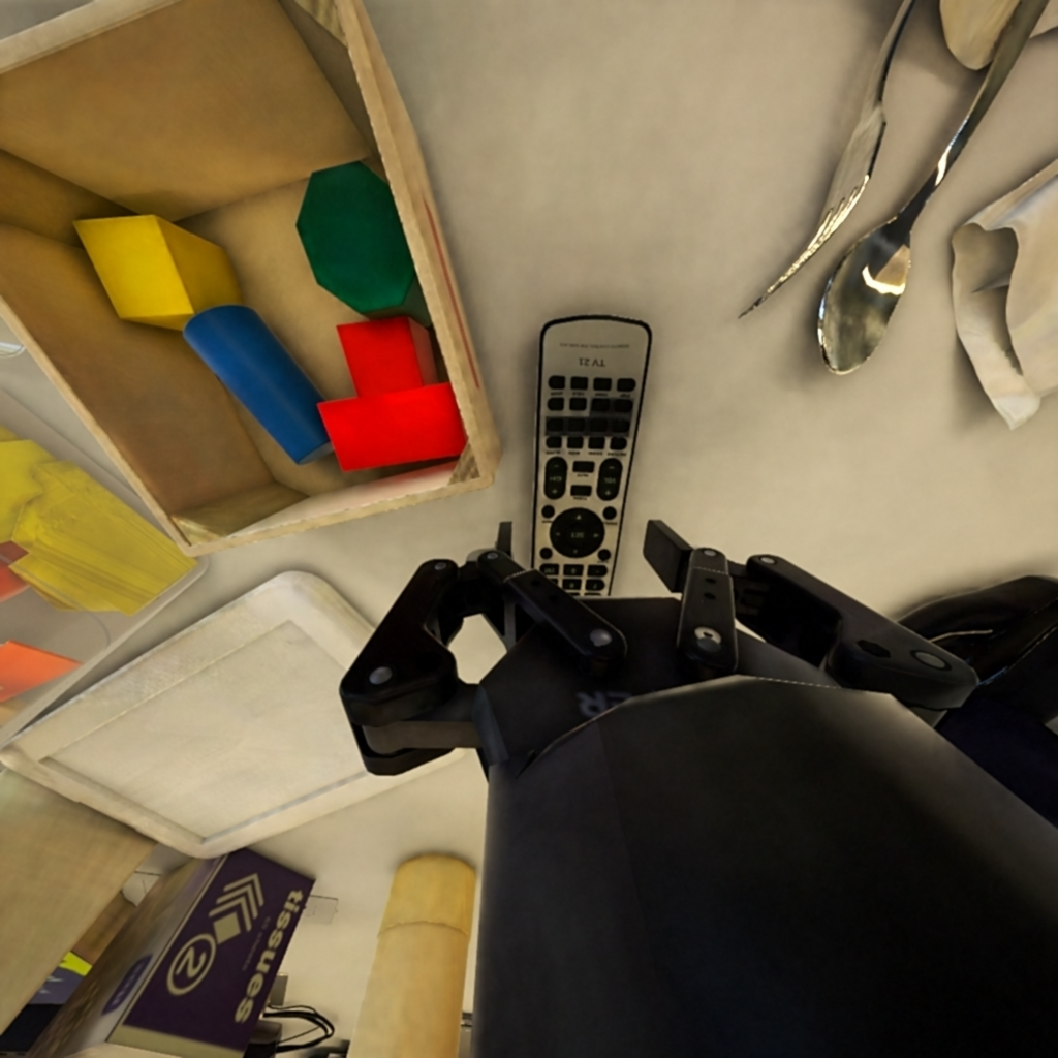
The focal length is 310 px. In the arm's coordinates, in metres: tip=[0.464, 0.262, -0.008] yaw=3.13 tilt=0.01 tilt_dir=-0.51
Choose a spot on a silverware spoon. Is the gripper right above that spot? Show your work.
Silverware spoon: at (844, 335)
Spot straight below the gripper: (571, 518)
Offset right in the picture ≈ 0.123 m
Offset up in the picture ≈ 0.095 m
Picture right, in the arm's axes = (cos(yaw), sin(yaw)) = (cos(3.13), sin(3.13)) = (-1.000, 0.012)
Picture up, in the arm's axes = (-sin(yaw), cos(yaw)) = (-0.012, -1.000)
Move = offset right × picture right + offset up × picture up = 0.123 × (-1.000, 0.012) + 0.095 × (-0.012, -1.000) = (-0.124, -0.094) m
Goal = tip + move = (0.464, 0.262) + (-0.124, -0.094) = (0.340, 0.168) m
Distance to move = √((-0.124)² + (-0.094)²) = 0.156 m
Lined up (within 0.02 m)? 0.156 ≥ 0.02, so no
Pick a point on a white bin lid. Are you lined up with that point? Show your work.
White bin lid: at (210, 717)
Spot straight below the gripper: (571, 518)
Offset right in the picture ≈ -0.275 m
Offset up in the picture ≈ -0.159 m
Picture right, in the arm's axes = (cos(yaw), sin(yaw)) = (cos(3.13), sin(3.13)) = (-1.000, 0.012)
Picture up, in the arm's axes = (-sin(yaw), cos(yaw)) = (-0.012, -1.000)
Move = offset right × picture right + offset up × picture up = -0.275 × (-1.000, 0.012) + (-0.159) × (-0.012, -1.000) = (0.277, 0.156) m
Goal = tip + move = (0.464, 0.262) + (0.277, 0.156) = (0.741, 0.418) m
Distance to move = √(0.277² + 0.156²) = 0.318 m
Lined up (within 0.02 m)? 0.318 ≥ 0.02, so no
